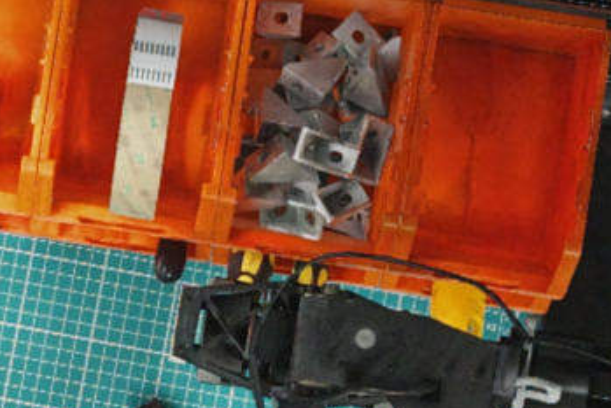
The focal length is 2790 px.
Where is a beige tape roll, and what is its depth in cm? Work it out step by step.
Pixel: (146, 168)
Edge pixels: (130, 216), (161, 10)
Apparent span = sqrt((161 - 130)**2 + (216 - 10)**2) = 208 px
Physical span ~ 11.9 cm
Depth = focal length * physical span / apparent span = 2790 * 11.9 / 208 = 159.6 cm
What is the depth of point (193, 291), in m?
1.591
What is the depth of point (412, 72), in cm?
160.7
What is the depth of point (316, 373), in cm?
146.2
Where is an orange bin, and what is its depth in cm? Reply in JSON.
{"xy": [485, 118], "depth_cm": 168.0}
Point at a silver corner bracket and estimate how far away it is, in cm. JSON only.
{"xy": [356, 53], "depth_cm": 165.2}
